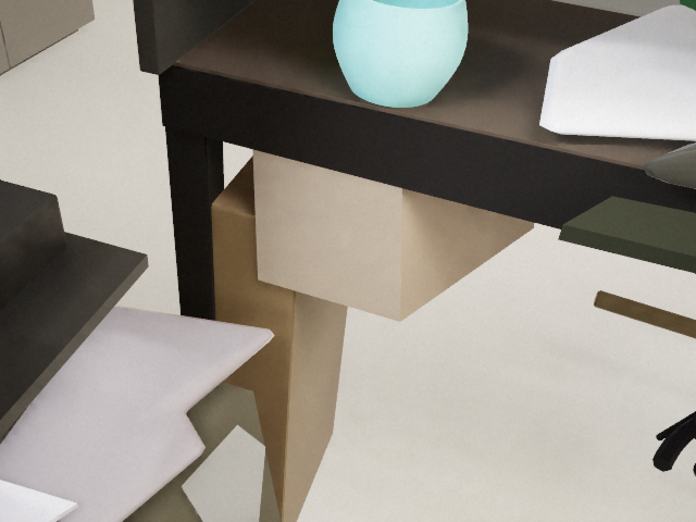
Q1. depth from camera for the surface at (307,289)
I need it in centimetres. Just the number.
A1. 70.8

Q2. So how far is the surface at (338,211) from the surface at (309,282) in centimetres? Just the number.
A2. 9.4

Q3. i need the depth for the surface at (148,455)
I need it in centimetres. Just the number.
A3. 49.8

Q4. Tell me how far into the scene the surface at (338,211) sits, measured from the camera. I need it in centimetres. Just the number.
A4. 63.9

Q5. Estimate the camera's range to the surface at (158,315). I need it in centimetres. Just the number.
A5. 61.6

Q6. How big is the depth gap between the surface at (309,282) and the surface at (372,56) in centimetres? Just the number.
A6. 17.1

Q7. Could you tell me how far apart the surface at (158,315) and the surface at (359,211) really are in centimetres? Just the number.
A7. 19.7

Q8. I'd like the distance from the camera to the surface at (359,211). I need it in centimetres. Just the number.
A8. 63.2

